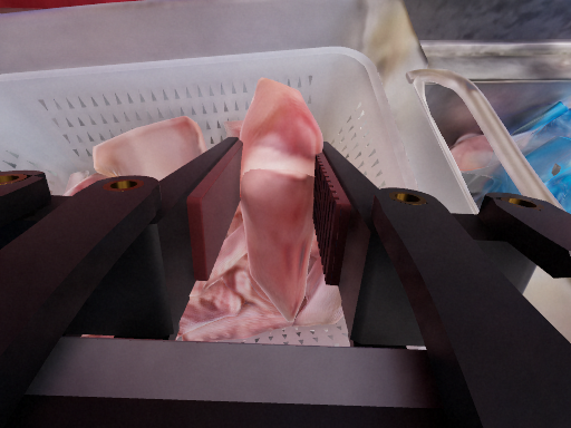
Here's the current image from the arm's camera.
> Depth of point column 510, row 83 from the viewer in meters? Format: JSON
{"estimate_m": 0.469}
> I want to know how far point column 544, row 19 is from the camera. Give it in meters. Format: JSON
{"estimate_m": 0.455}
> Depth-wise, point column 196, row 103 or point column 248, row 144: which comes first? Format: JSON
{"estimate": "point column 248, row 144"}
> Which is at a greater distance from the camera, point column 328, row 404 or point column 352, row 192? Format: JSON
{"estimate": "point column 352, row 192"}
